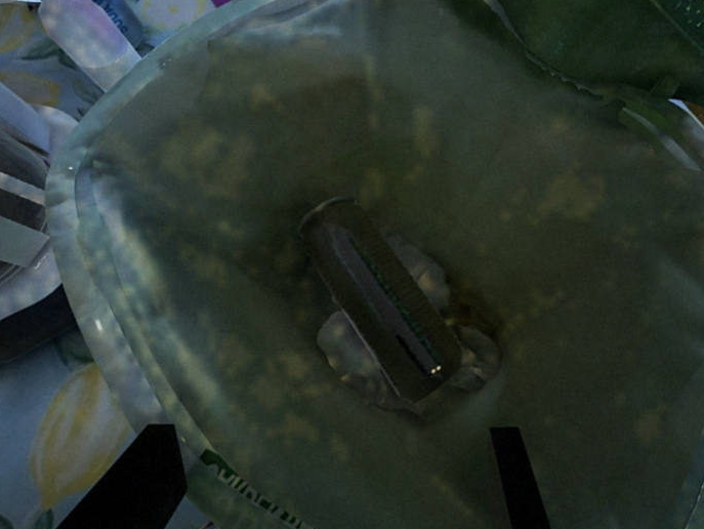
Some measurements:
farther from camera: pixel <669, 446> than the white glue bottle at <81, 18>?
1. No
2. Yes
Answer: 1. No
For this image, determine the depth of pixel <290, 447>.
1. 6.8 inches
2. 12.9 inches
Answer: 1. 6.8 inches
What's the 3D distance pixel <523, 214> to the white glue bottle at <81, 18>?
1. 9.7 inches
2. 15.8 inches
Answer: 2. 15.8 inches
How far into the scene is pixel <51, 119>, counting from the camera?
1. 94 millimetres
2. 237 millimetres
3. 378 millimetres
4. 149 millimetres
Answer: 3. 378 millimetres
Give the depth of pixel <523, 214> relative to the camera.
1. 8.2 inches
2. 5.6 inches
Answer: 1. 8.2 inches
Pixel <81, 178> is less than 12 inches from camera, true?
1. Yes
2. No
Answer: 1. Yes
